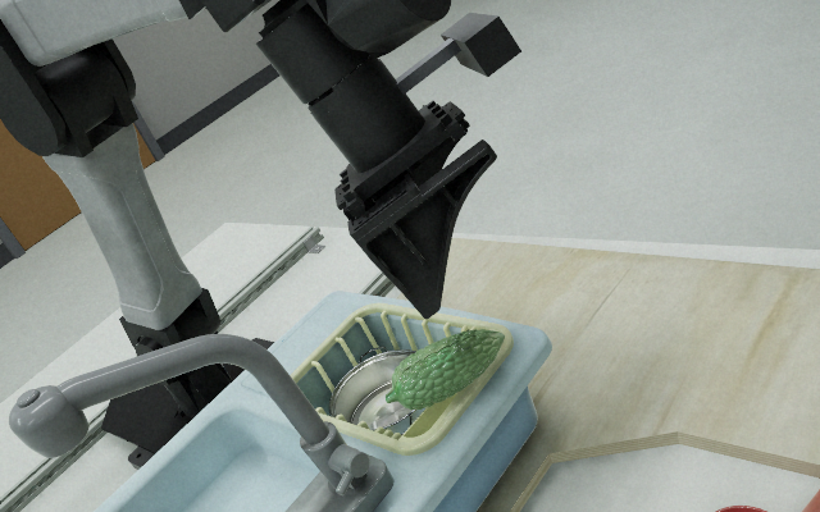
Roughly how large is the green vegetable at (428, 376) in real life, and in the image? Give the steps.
Actual size ≈ 10.3 cm
Opposite edges: (385, 400), (504, 335)
Apparent size = √((504 - 385)² + (400 - 335)²) = 136 px
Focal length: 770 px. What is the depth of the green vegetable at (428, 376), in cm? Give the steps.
Depth = focal length · actual size / apparent size = 770 · 10.3 / 136 = 58.3 cm
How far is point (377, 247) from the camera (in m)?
0.488
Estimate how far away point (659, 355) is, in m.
0.677
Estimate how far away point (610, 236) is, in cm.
220.3
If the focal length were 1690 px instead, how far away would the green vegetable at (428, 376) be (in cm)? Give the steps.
Depth = focal length · actual size / apparent size = 1690 · 10.3 / 136 = 128.0 cm
